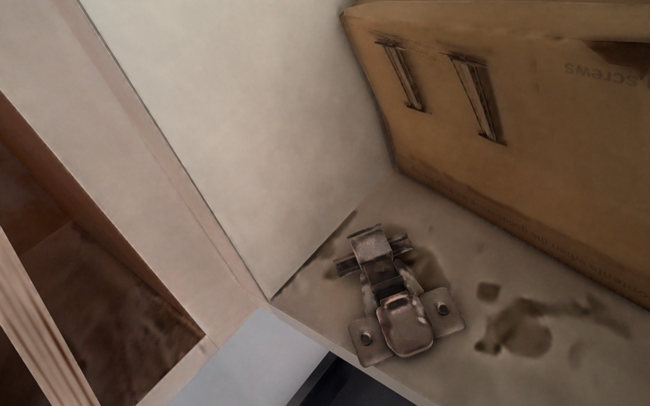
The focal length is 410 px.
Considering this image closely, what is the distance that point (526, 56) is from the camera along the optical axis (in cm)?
16.1

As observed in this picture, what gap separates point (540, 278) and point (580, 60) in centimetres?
13.1

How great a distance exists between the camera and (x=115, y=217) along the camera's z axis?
0.211 m

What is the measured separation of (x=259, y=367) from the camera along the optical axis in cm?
75.5

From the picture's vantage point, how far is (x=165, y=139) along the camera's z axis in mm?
199

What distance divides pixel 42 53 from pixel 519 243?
0.266 metres

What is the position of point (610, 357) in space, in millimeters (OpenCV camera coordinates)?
(131, 71, 188)

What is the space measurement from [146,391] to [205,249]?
3.69 inches

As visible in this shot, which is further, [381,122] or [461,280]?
[381,122]

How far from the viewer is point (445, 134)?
25.9 centimetres

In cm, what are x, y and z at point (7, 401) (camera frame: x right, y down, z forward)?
(-21.6, 13.6, 28.0)

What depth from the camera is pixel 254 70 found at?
227 mm

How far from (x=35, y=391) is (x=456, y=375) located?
0.277 metres

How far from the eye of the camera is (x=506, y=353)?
0.667 feet

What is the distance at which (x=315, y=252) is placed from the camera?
299 millimetres

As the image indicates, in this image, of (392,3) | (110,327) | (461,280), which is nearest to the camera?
(392,3)

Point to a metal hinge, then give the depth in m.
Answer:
[389,324], 0.217 m

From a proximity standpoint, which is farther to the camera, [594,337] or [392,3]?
[392,3]
